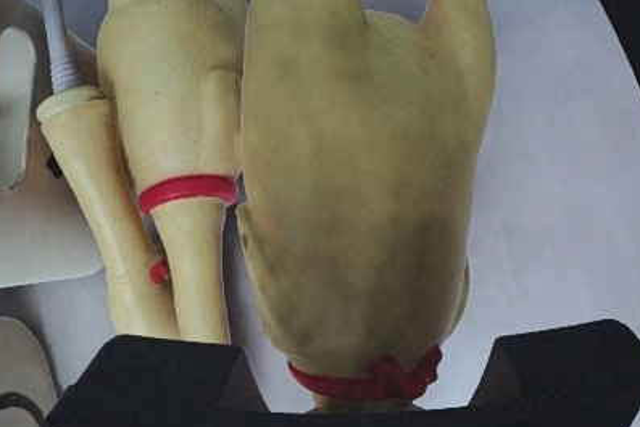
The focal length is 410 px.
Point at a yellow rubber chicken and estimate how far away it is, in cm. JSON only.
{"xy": [386, 158], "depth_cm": 10.3}
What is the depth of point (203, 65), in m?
0.185
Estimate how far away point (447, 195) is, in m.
0.110
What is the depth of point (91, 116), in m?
0.160
